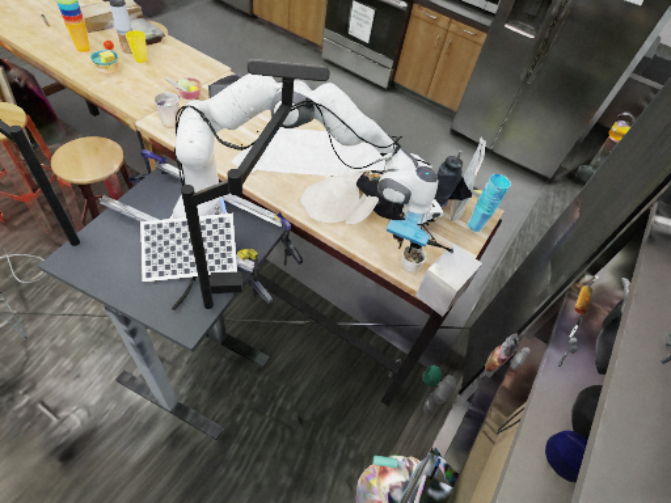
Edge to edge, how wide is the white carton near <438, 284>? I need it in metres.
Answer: 0.22
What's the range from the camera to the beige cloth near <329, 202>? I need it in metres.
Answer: 1.67
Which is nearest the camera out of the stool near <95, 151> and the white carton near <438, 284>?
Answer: white carton
